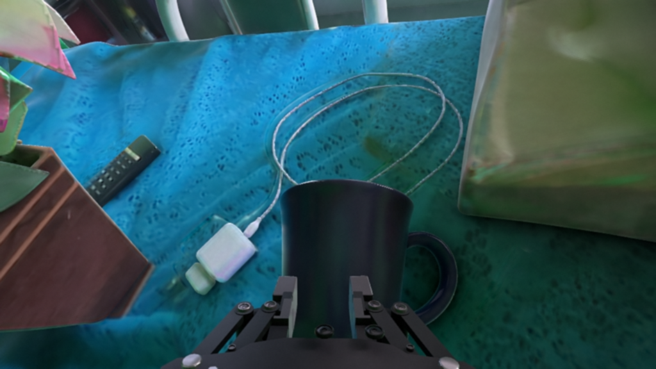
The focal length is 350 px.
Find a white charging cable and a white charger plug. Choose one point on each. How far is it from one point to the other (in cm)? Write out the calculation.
White charging cable: at (253, 229), depth ≈ 31.9 cm
White charger plug: at (225, 245), depth ≈ 30.6 cm
Difference across the image ≈ 2.4 cm
Depth difference = 31.9 − 30.6 = 1.3 cm
Total distance = √(difference across the image² + depth difference²) = √(2.4² + 1.3²) = 2.7 cm
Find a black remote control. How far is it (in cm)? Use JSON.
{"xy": [138, 153], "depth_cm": 42.1}
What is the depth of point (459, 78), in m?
0.367
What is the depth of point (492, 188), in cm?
23.7
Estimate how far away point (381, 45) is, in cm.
43.2
